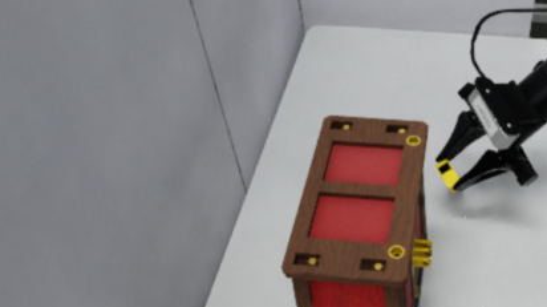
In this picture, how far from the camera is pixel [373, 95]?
Along the camera's viewing axis, pixel [373, 95] is 104.6 cm out.
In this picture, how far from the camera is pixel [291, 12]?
Along the camera's viewing axis, pixel [291, 12] is 113.2 cm out.
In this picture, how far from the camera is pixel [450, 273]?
Along the camera's viewing axis, pixel [450, 273] is 78.6 cm out.
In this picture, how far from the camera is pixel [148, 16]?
Along the camera's viewing axis, pixel [148, 16] is 65.5 cm out.
